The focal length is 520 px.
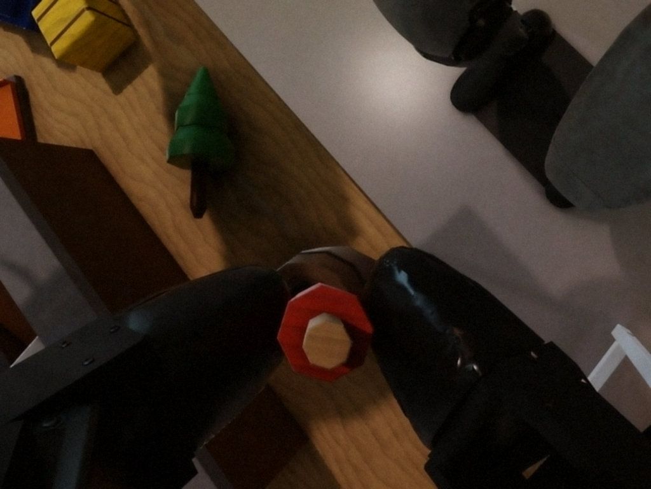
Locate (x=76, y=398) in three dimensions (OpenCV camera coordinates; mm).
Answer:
(-32, 20, 66)

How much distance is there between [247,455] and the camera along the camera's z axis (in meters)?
0.201

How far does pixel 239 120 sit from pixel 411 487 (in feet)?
0.592

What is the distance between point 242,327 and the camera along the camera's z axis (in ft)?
0.276

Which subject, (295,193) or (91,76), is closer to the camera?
(295,193)

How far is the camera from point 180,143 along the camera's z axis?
0.220 metres

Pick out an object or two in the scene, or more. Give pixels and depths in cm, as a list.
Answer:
- yellow block (68, 21): 23.5 cm
- fir (201, 100): 22.5 cm

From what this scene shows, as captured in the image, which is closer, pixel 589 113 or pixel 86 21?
pixel 86 21

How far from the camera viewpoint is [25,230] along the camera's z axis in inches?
7.98

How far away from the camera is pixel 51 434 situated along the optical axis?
0.060 m

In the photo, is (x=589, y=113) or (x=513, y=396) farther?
(x=589, y=113)

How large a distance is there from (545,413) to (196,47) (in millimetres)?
232

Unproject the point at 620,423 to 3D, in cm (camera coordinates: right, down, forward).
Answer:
(3.8, 2.3, 6.6)

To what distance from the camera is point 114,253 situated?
226 mm

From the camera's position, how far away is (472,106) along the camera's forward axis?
915mm

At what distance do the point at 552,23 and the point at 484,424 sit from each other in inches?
37.29

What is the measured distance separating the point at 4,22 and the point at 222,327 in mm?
296

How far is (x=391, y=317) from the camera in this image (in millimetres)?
85
